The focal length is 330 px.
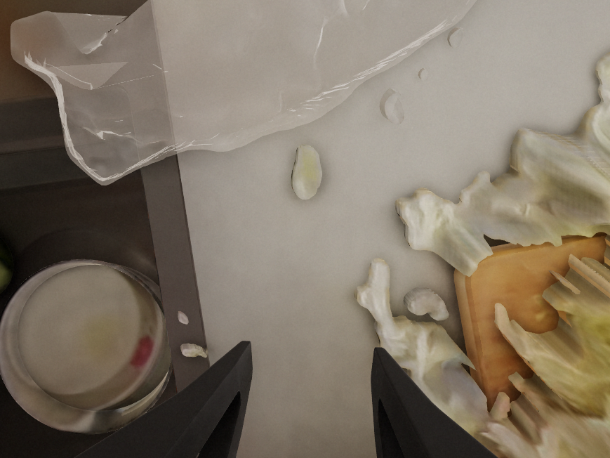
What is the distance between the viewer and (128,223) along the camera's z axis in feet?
1.31

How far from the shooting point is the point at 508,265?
17.0 cm

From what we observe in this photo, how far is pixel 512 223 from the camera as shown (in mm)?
180

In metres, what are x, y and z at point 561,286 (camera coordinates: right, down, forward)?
(0.136, 0.030, 0.167)

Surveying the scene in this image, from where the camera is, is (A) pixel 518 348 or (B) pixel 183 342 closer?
(A) pixel 518 348

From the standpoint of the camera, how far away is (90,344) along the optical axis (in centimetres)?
36.2

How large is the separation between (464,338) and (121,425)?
346 millimetres

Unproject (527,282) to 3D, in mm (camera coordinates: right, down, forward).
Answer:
(120, 28, 170)

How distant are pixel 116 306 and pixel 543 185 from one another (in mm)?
393

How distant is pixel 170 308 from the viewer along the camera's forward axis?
0.650 feet

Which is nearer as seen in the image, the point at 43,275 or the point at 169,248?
the point at 169,248

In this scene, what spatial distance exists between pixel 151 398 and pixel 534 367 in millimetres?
349

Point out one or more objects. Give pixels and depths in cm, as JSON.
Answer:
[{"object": "clear plastic bag", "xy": [181, 79], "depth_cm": 17.0}, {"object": "cabbage shred", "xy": [305, 165], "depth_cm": 18.9}]

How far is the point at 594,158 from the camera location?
0.17 metres

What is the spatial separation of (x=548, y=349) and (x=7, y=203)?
540mm

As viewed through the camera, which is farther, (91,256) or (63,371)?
(91,256)

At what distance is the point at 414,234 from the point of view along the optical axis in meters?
0.19

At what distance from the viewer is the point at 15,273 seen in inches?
16.08
